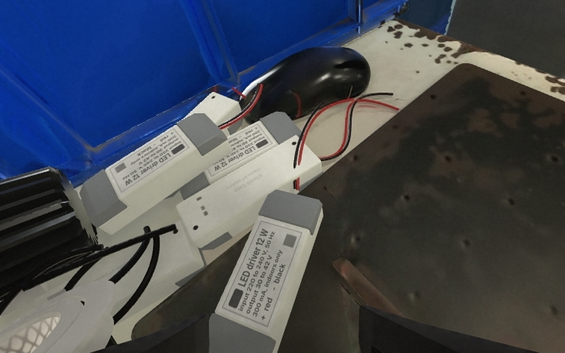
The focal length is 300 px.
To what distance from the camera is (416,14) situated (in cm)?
70.0

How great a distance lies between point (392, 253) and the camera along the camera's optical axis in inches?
6.31

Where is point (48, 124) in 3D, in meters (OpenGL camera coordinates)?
(-0.171, 0.038, -0.216)

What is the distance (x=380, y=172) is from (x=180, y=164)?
0.412ft

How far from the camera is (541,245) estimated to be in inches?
5.89

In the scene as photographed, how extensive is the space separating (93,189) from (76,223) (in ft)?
0.07

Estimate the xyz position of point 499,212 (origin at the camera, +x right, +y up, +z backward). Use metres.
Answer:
(0.119, -0.020, -0.163)

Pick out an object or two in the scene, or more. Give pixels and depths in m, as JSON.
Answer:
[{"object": "white driver box", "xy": [251, 284], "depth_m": 0.141}, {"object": "upturned driver box", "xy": [225, 218], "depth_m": 0.174}]

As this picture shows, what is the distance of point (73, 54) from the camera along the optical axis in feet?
0.64

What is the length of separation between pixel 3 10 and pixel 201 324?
0.663 feet

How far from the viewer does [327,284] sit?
15.7 cm

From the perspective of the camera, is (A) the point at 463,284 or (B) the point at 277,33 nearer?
(A) the point at 463,284

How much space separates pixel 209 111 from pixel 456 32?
41.0 centimetres

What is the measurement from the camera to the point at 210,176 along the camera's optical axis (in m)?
0.19

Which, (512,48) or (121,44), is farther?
(512,48)

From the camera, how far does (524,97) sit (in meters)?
0.20

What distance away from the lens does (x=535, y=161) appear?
17.6 cm

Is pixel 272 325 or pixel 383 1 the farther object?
pixel 383 1
